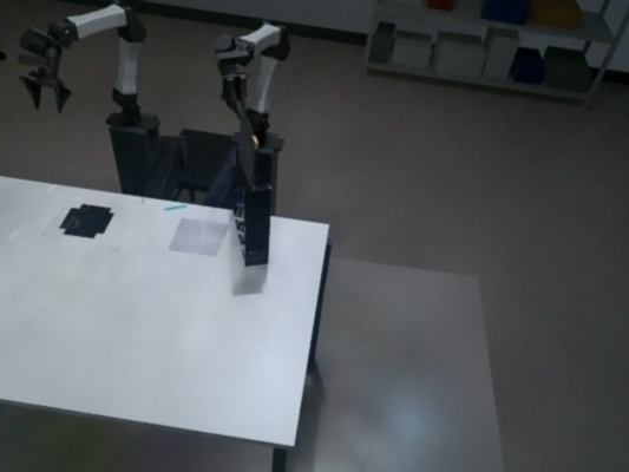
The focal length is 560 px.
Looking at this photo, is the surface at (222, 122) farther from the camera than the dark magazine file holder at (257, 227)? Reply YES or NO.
YES

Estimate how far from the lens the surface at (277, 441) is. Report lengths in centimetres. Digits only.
131

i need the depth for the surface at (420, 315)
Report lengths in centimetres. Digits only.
258

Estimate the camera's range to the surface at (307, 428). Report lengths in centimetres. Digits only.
214

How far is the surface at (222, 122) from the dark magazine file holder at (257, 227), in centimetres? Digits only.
213

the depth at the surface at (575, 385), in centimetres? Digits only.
238

